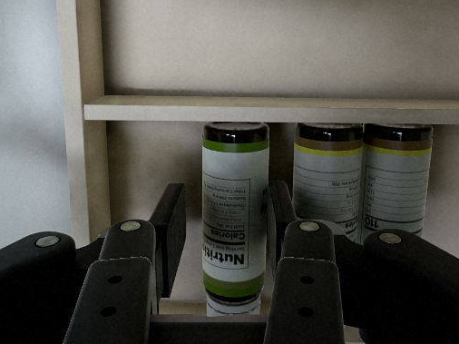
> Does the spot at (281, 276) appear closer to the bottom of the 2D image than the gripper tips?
yes
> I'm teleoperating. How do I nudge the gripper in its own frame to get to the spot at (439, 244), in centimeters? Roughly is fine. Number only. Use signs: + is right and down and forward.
(+9, +2, +1)
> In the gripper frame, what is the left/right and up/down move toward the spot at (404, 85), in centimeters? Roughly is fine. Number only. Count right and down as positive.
(+7, -4)
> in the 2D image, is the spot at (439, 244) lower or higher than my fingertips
lower
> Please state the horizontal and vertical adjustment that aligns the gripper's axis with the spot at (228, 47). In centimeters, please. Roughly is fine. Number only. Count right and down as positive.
(+0, -6)
